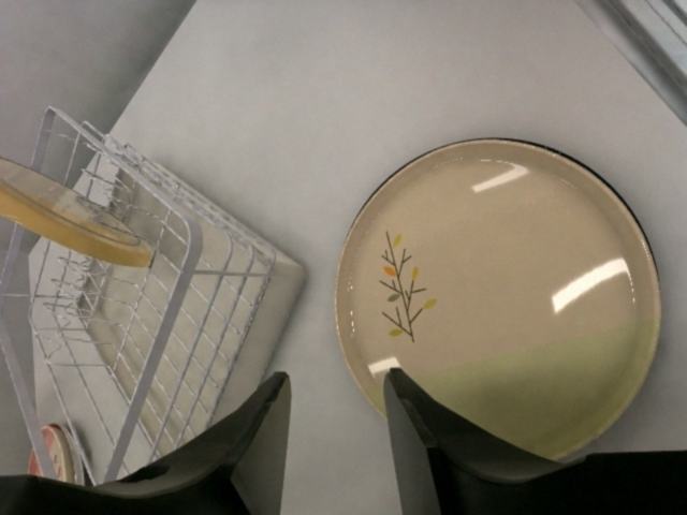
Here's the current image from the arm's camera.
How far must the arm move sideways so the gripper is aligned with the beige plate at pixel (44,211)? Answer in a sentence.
The lateral offset of the beige plate at pixel (44,211) from the gripper fingertips is 0.263 m to the left.
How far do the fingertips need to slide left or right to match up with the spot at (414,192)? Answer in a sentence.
The left/right displacement of the spot at (414,192) relative to the tool tip is 0.065 m to the right.
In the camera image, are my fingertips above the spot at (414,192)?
No.
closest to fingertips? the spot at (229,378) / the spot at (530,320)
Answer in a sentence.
Comparing distances from the fingertips to the spot at (229,378) and to the spot at (530,320), the shorter one belongs to the spot at (530,320).
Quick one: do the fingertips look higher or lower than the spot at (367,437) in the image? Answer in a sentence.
In the image, the fingertips appear higher than the spot at (367,437).
